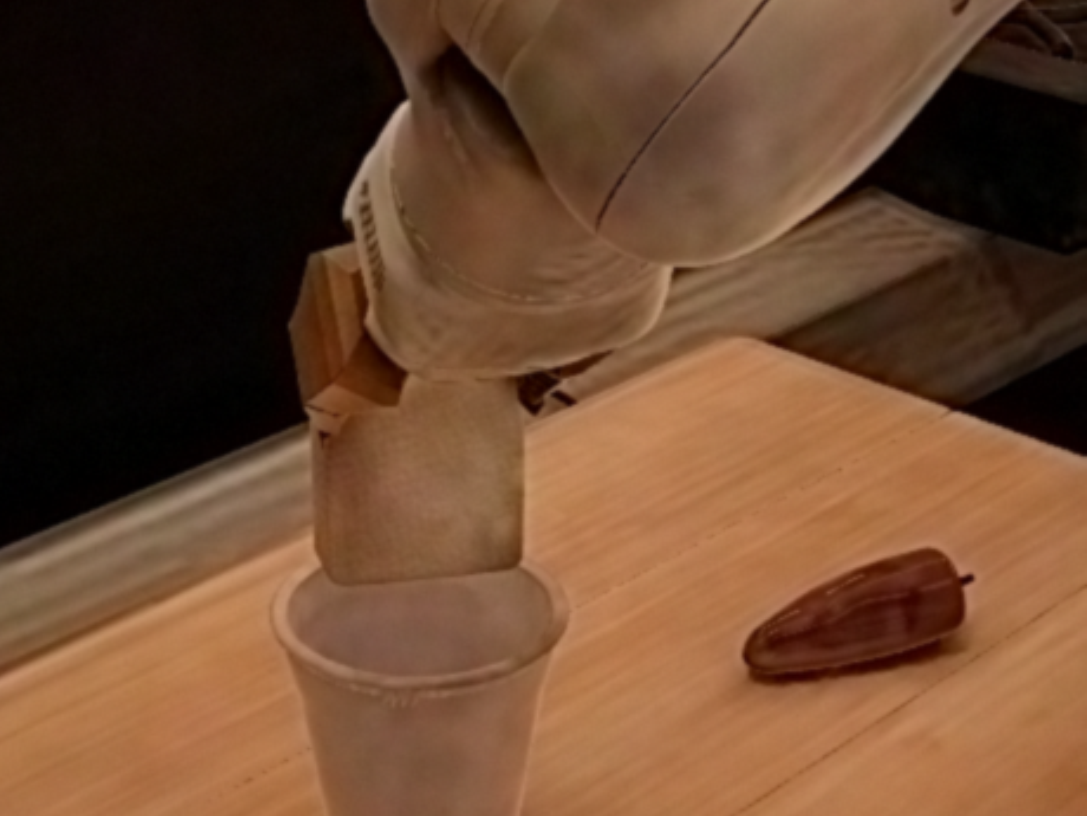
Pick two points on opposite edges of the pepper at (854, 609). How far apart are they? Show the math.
Actual size ≈ 3.9 cm
Edge pixels: (842, 572), (871, 659)
Size in pixels = √((871 - 842)² + (659 - 572)²) = 92 px
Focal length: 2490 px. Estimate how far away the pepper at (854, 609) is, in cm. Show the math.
Distance from the camera = focal length × actual size / size in pixels = 2490 × 3.9 / 92 = 105.6 cm
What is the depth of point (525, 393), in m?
0.85
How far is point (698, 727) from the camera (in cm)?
103.6
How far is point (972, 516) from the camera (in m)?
1.20
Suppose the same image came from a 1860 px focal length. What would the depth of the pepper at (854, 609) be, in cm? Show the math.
Distance from the camera = focal length × actual size / size in pixels = 1860 × 3.9 / 92 = 78.8 cm
